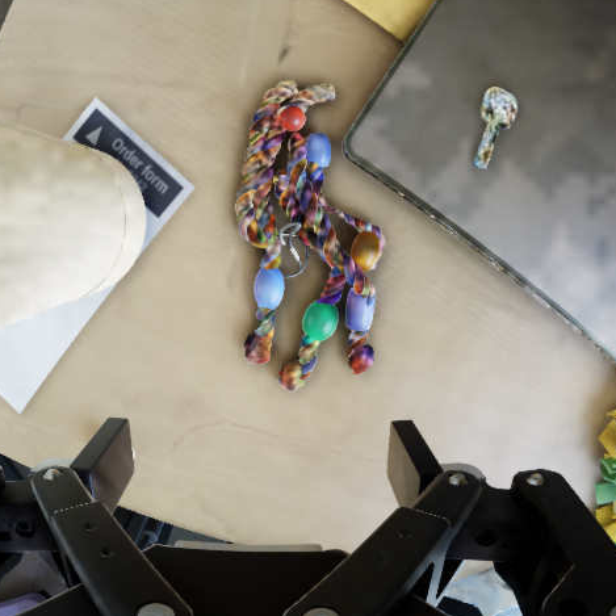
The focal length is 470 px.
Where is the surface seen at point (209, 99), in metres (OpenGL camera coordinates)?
(-0.060, 0.128, -0.266)

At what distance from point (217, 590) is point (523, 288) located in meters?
0.273

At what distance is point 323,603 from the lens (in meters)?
0.064

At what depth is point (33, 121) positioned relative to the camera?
26.0 cm

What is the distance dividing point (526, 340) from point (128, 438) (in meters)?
0.268

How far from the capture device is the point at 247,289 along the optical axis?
290 millimetres

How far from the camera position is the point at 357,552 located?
0.252 ft

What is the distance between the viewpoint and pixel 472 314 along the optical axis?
0.301 m

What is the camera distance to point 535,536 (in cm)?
9.9

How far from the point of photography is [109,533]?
0.077 metres

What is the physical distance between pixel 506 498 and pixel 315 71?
10.08 inches

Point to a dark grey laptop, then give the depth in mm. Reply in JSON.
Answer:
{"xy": [566, 206], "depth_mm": 272}

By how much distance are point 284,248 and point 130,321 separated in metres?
0.110

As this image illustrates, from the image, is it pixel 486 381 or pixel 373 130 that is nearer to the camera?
pixel 373 130

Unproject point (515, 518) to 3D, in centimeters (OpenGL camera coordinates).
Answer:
(5.0, -5.1, -9.8)

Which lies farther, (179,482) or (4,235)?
(179,482)

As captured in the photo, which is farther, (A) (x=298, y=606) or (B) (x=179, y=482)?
(B) (x=179, y=482)

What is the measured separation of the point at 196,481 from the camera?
12.36 inches

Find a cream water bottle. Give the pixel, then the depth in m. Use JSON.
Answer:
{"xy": [38, 234], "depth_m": 0.142}
